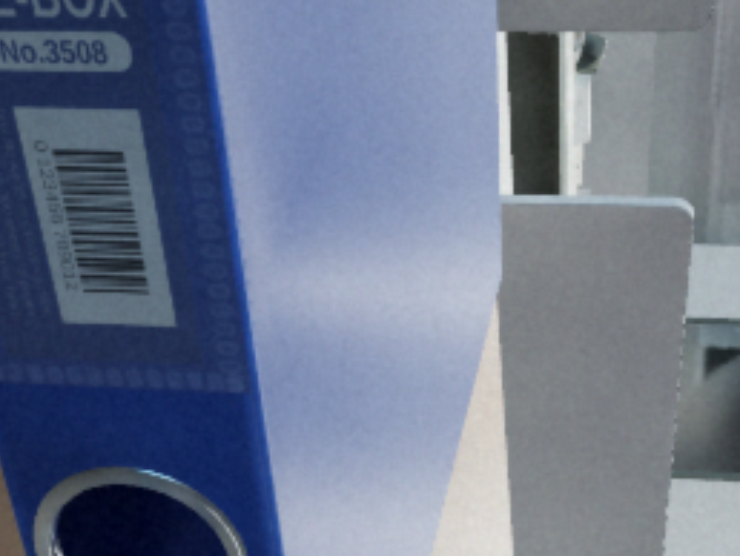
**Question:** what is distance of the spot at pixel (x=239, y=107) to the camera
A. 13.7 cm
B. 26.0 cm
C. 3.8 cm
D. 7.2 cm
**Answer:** A.

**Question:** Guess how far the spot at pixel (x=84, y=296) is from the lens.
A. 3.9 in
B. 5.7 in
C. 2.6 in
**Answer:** B.

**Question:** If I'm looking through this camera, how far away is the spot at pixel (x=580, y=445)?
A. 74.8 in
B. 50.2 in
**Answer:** A.

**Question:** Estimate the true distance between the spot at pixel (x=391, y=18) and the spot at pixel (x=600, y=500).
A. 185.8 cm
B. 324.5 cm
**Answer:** A.

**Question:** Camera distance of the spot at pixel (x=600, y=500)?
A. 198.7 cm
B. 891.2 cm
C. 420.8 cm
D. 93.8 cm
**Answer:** A.

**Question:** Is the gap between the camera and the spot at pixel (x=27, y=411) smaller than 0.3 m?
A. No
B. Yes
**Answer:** B.

